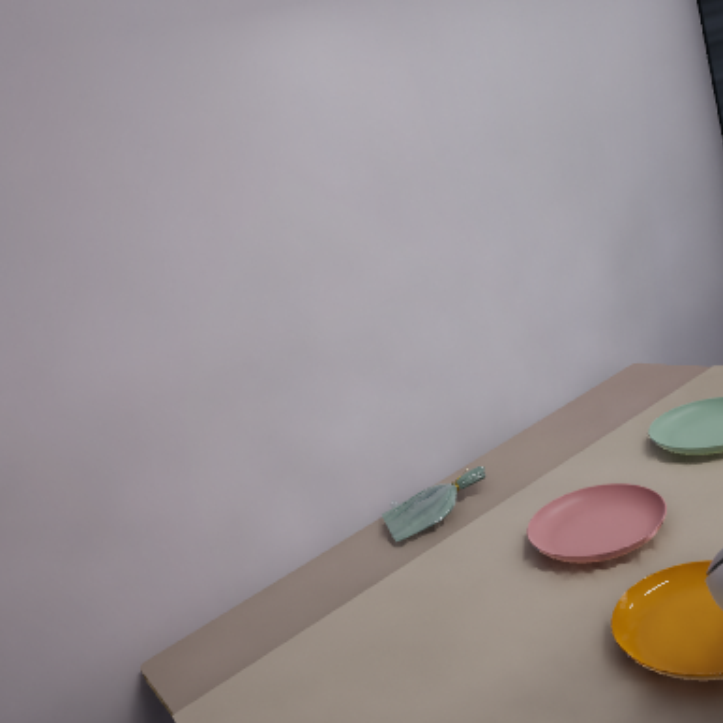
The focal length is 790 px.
**Distance from camera: which is greater, the pink plate @ (x=566, y=523) or the spot at (x=688, y=193)?**
The spot at (x=688, y=193)

**distance from camera to the spot at (x=662, y=353), in feet?**
About 5.6 ft

**Depth of the spot at (x=163, y=163) from the viewer, in feet?**
About 3.7 ft

